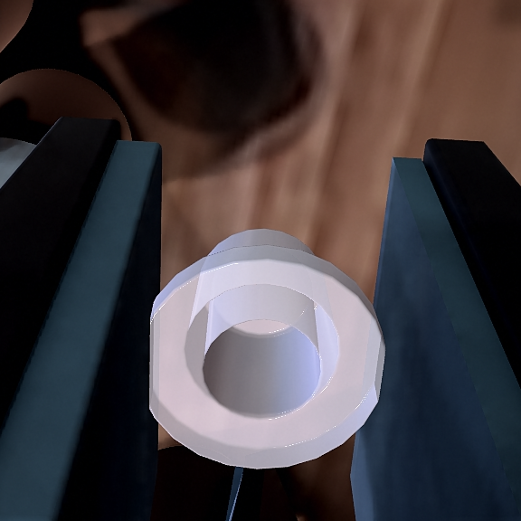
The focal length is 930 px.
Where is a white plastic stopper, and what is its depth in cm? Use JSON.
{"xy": [274, 365], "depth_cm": 7.1}
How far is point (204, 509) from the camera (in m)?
0.16
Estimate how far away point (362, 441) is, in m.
0.07
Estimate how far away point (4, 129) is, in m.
0.12
